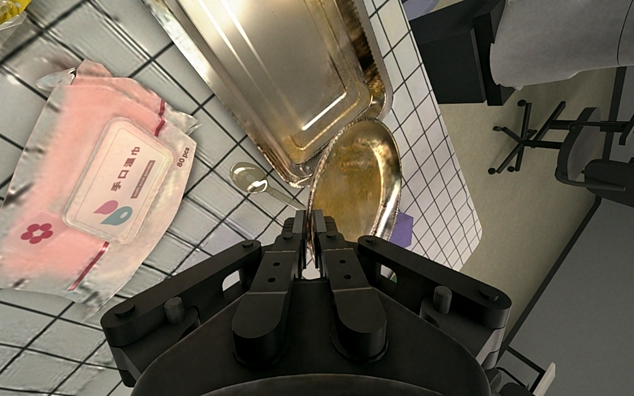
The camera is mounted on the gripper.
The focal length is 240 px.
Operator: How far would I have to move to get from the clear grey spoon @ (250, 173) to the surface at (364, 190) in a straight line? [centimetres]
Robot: 13.0
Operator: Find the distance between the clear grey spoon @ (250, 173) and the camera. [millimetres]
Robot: 270
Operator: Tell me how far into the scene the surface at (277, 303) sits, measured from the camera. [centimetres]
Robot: 6.4
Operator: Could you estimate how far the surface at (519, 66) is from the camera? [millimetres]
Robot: 388
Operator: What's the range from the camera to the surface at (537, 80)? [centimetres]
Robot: 41.4
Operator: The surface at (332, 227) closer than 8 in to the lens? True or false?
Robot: True.
